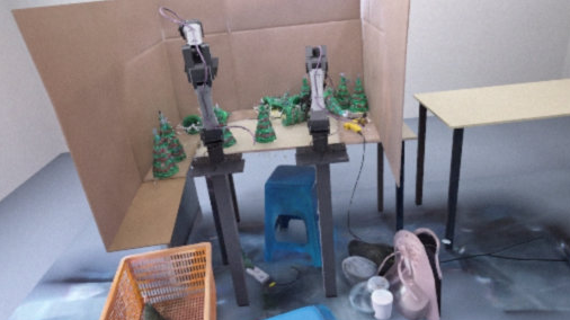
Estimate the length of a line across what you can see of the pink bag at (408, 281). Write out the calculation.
Physical size ≈ 37.0 cm
Edge pixels: (407, 318), (410, 232)
Apparent size = √((410 − 407)² + (318 − 232)²) = 86 px
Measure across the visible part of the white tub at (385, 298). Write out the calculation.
Physical size ≈ 12.5 cm
Edge pixels: (382, 289), (382, 319)
Apparent size = 319 − 289 = 30 px
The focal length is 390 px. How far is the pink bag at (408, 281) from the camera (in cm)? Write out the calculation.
Depth = focal length × physical size / apparent size = 390 × 37.0 / 86 = 167.8 cm
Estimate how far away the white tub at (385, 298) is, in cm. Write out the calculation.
Depth = focal length × physical size / apparent size = 390 × 12.5 / 30 = 162.5 cm
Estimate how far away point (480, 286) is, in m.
1.83
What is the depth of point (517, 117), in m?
1.79
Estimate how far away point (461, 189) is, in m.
2.63
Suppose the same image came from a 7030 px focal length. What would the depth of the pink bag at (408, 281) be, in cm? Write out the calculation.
Depth = focal length × physical size / apparent size = 7030 × 37.0 / 86 = 3024.5 cm
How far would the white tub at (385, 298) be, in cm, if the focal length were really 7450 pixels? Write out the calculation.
Depth = focal length × physical size / apparent size = 7450 × 12.5 / 30 = 3104.2 cm
